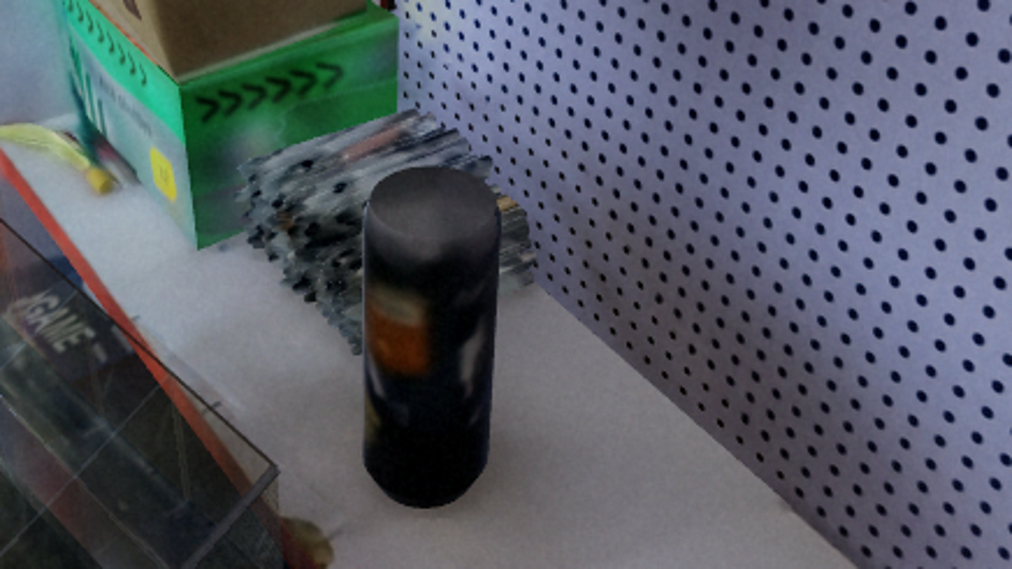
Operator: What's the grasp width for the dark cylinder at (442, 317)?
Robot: around 0.066 m
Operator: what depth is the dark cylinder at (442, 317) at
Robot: around 0.578 m
